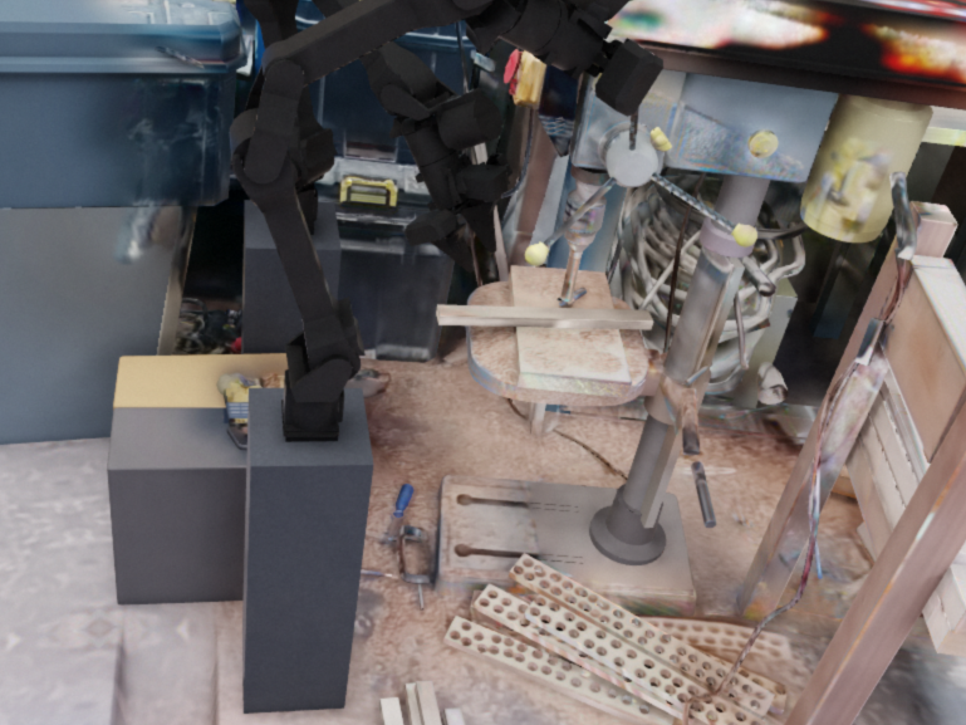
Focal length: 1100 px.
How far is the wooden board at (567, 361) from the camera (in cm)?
152.0
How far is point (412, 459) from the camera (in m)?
1.96
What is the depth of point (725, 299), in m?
1.45
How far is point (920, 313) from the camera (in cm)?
125.7
